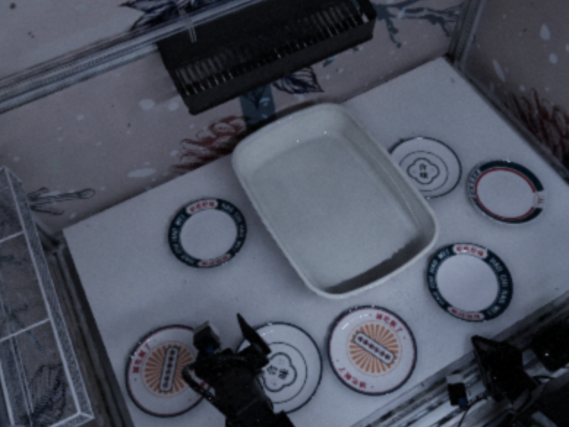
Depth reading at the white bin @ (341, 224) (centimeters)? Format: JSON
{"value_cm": 112.1}
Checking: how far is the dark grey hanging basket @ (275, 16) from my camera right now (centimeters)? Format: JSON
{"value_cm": 93.2}
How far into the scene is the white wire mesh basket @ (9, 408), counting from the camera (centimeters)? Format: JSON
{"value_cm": 61.9}
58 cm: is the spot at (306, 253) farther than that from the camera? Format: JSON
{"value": true}
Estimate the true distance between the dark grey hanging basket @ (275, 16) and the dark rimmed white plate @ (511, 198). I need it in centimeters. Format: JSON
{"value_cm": 67.3}
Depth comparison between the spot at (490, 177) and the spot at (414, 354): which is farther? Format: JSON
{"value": "spot at (490, 177)"}
